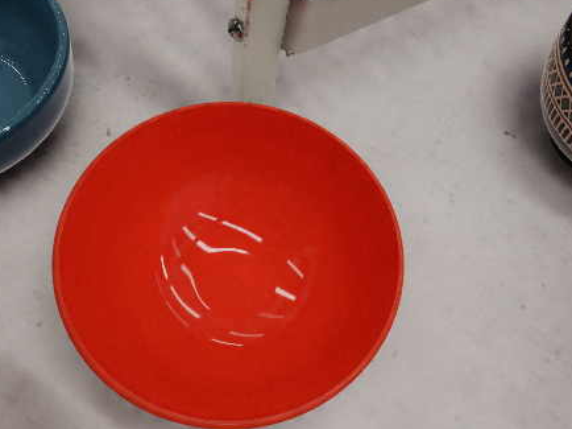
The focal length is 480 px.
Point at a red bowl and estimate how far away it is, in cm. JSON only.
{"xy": [210, 213], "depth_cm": 20.4}
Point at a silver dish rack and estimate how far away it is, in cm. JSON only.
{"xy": [257, 7], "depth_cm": 17.7}
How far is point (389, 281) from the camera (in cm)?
16.4
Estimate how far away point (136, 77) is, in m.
0.249
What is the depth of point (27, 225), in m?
0.204
